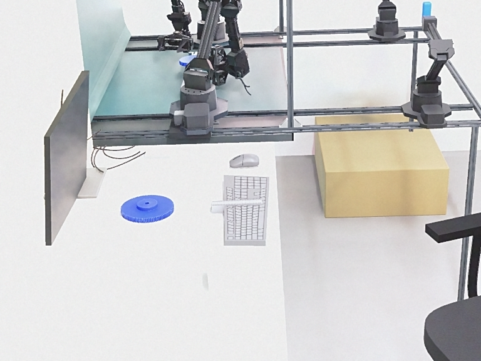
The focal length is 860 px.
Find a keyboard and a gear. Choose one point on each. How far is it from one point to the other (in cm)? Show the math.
Keyboard: at (245, 233), depth ≈ 227.1 cm
Gear: at (155, 207), depth ≈ 243.3 cm
Offset across the image ≈ 26.1 cm
Depth offset = 243.3 - 227.1 = 16.2 cm
Distance = √(offset across the image² + depth offset²) = √(26.1² + 16.2²) = 30.7 cm
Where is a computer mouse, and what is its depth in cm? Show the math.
Location: (242, 163)
Edge pixels: (229, 161), (259, 159)
Size in pixels = √((259 - 229)² + (161 - 159)²) = 30 px
True size ≈ 9.6 cm
Distance = focal length × true size / size in pixels = 860 × 9.6 / 30 = 275.2 cm
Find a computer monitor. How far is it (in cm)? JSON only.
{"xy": [68, 183], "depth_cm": 237.4}
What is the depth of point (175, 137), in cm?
288.0
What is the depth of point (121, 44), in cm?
377.4
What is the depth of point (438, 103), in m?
2.942
